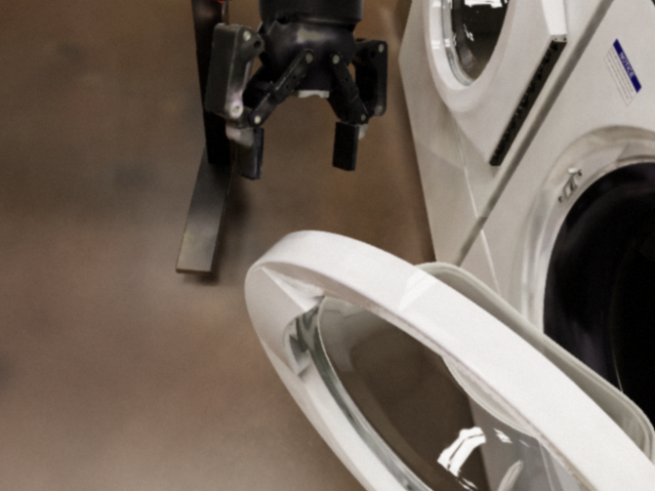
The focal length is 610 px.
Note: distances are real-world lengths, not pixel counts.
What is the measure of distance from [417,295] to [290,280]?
15.7 centimetres

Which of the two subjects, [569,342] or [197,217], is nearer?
[569,342]

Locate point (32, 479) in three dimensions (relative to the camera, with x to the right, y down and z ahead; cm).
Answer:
(-50.1, 39.9, 108.0)

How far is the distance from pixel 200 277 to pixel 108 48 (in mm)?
727

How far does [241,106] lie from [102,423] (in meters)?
0.912

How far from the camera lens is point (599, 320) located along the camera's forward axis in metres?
0.852

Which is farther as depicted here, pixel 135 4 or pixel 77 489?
pixel 135 4

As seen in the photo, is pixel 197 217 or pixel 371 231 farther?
pixel 371 231

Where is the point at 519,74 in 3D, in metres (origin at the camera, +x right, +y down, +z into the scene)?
(0.263, -0.234, 0.811)

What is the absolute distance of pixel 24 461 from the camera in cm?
109.3

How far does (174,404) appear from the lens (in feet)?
3.812

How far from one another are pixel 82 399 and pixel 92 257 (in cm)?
30.0

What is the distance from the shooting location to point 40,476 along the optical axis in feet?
3.553

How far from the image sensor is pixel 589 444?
1.245 ft

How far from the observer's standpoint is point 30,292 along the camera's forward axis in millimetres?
1249

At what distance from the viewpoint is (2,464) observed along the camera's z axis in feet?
3.570

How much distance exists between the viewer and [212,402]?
1169 mm
